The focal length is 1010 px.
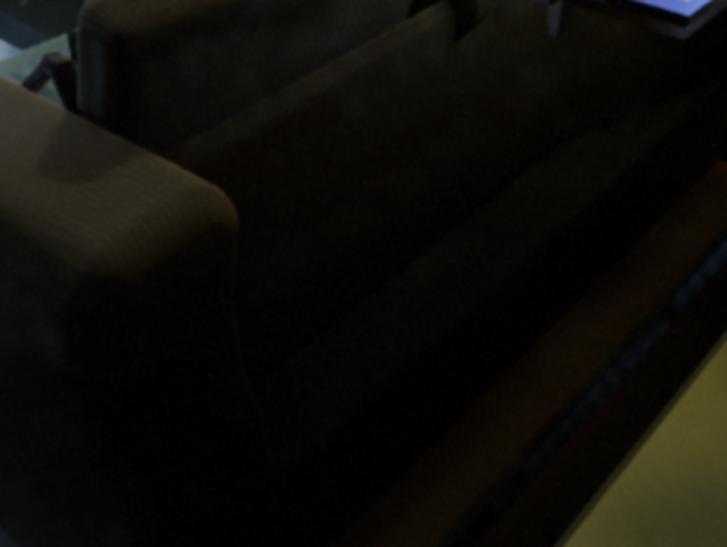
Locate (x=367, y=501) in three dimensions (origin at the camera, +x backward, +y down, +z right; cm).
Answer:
(-160.5, 35.0, 0.4)

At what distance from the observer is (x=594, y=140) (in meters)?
1.981

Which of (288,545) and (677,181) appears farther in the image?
(677,181)

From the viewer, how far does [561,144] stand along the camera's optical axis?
6.446 feet

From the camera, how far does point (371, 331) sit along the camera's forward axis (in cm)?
153.5

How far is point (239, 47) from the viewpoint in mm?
1140

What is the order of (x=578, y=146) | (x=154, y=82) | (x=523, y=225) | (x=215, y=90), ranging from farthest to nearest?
(x=578, y=146) → (x=523, y=225) → (x=215, y=90) → (x=154, y=82)

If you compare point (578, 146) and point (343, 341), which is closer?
point (343, 341)

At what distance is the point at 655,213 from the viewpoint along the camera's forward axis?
7.237 ft

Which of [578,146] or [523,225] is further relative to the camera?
[578,146]

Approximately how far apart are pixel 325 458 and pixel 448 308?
1.052 ft

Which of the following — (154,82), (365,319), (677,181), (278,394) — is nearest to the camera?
(154,82)

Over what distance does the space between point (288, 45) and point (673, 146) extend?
114.8 cm

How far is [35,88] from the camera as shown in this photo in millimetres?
1241

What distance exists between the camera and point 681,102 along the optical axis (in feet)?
6.925

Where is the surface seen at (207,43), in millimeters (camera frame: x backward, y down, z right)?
(-1101, -254, -172)

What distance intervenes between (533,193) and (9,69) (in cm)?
99.4

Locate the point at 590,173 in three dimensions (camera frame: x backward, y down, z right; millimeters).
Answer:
(-1893, -185, 413)

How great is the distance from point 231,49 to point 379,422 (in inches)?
24.67

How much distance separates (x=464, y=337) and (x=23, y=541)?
0.740m

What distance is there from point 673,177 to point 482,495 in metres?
0.910

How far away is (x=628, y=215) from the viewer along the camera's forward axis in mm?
2060

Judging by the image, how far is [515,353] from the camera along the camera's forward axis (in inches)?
73.50
